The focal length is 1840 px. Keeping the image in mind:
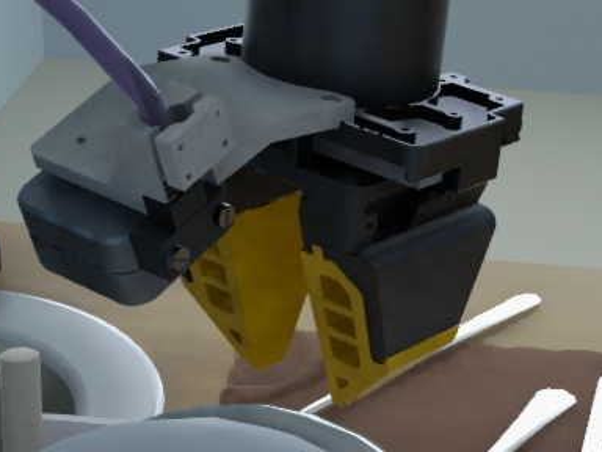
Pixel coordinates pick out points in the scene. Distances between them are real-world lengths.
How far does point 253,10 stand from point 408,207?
0.070 metres

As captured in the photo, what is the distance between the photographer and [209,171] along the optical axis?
18.11 inches

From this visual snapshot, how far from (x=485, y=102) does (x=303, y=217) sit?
0.065 m

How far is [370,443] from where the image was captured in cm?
17.5

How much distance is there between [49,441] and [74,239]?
0.113m

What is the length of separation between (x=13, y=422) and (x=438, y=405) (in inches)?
14.77

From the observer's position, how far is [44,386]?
0.643 metres

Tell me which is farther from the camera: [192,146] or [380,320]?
[380,320]

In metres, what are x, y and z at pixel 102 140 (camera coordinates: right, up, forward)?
(-0.051, 0.022, 0.476)

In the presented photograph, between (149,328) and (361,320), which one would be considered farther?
(149,328)

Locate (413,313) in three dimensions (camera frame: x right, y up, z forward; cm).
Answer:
(3.2, -2.5, 51.9)

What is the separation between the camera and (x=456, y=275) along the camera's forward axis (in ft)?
1.742

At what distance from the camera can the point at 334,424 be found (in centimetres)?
17.9

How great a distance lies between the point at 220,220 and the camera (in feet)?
1.511

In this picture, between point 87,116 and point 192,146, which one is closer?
point 192,146

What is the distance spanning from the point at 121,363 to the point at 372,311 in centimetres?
15.0

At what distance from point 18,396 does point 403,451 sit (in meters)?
0.348

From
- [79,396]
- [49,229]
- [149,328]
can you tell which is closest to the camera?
[49,229]

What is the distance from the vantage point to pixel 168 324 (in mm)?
662

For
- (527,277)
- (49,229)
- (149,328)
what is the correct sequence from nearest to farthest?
(49,229) → (149,328) → (527,277)

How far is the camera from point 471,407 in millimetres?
608

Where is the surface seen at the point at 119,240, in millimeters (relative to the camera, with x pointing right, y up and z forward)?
(-45, -4, 458)

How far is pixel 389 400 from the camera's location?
2.002ft
